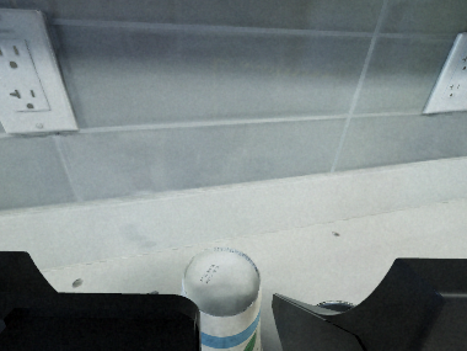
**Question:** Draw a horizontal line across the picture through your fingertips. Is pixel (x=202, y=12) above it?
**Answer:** Yes.

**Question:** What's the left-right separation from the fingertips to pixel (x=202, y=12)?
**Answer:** Approximately 1.7 centimetres to the left.

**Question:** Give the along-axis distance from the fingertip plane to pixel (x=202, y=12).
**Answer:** About 17.4 centimetres.

